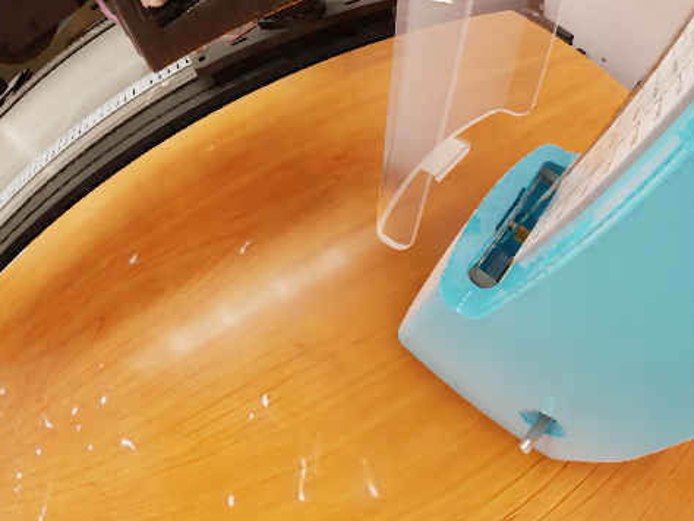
- With the clear metronome cover at <486, 30> as zero, what's the depth of point <176, 365>, in centimetres? No need to be exact.
- 8 centimetres
- With point <371, 425> as zero, what's the depth of point <343, 261>, in centimetres? No need to be exact.
- 4 centimetres
- With point <557, 289> as zero, what's the depth of point <157, 274>, in centimetres? No need to be exact.
- 13 centimetres
- With point <359, 376> as zero, what's the depth of point <256, 92>, in centimetres? No need to be exact.
- 10 centimetres
- Distance between point <157, 274> and the clear metronome cover at <486, 30> please
[centimetres] No need to be exact.
- 20 centimetres
